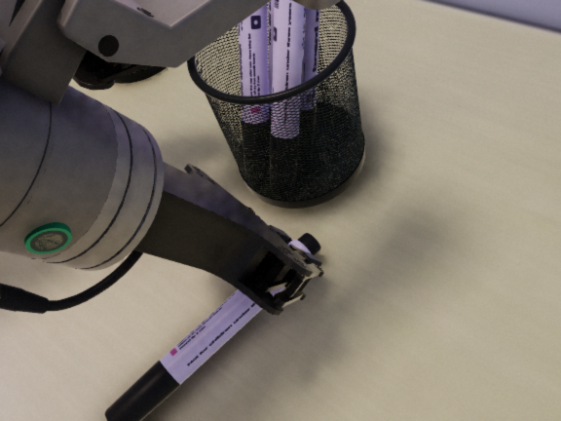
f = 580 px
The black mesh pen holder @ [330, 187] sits 37.1 centimeters from the camera.
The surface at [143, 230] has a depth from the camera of 19.3 centimeters.
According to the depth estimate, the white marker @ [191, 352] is 30.5 centimeters from the camera.
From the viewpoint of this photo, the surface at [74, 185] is 16.4 centimeters away.
